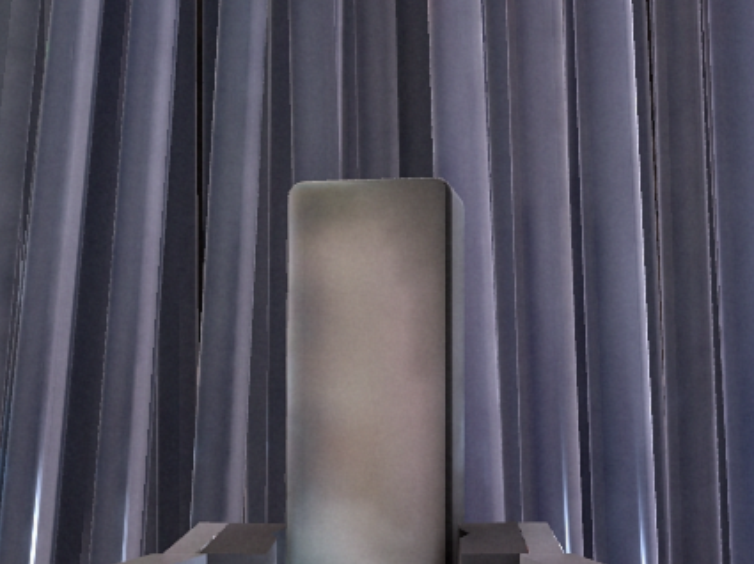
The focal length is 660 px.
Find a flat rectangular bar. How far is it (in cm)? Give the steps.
Pixel: (400, 346)
Endpoints: (285, 381), (464, 381)
Size in pixels = 464 − 285 = 179 px
Actual size ≈ 2.9 cm
Depth = focal length × actual size / size in pixels = 660 × 2.9 / 179 = 10.7 cm
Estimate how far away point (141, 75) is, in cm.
13.7
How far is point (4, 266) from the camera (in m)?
0.140
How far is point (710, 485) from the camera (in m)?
0.137
